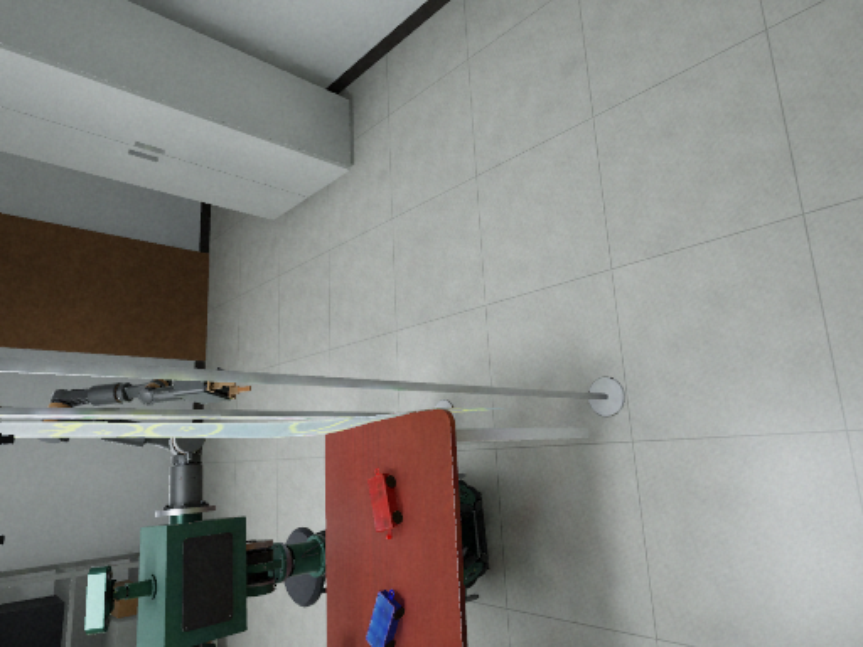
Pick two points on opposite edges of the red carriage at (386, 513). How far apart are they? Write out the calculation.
Real size ~ 17.7 cm
Opposite edges: (380, 473), (391, 538)
Size in the image = sqrt((391 - 380)**2 + (538 - 473)**2) = 66 px
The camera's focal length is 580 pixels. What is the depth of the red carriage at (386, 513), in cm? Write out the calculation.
Distance from the camera = focal length * real size / size in the image = 580 * 17.7 / 66 = 155.5 cm
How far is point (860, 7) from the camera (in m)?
1.59
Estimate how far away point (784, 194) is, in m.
1.68
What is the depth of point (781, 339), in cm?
164.0
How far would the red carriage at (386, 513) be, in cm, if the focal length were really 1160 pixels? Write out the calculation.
Distance from the camera = focal length * real size / size in the image = 1160 * 17.7 / 66 = 311.1 cm
